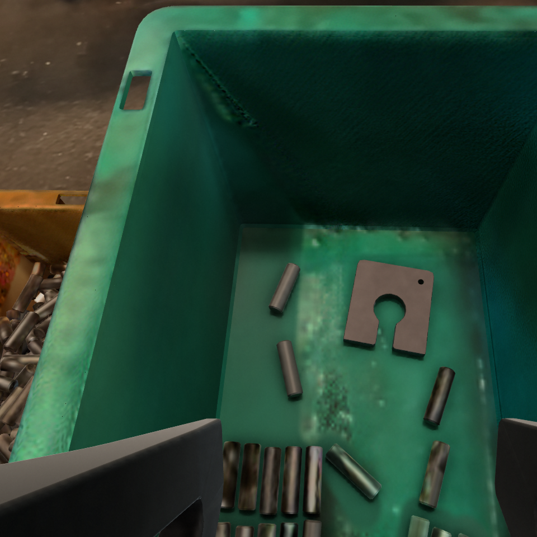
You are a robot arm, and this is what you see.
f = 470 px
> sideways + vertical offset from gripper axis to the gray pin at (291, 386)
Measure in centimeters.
left: 2.3 centimeters, down: 6.4 centimeters
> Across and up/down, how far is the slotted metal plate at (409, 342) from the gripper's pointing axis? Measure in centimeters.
right: 4.8 centimeters, down: 4.3 centimeters
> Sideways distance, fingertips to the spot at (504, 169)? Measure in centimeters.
right: 10.0 centimeters
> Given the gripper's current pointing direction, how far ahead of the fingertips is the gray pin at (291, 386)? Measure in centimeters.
18.1 centimeters
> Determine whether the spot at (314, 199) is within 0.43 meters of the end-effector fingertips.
yes
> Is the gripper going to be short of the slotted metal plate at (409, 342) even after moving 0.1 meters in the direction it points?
yes
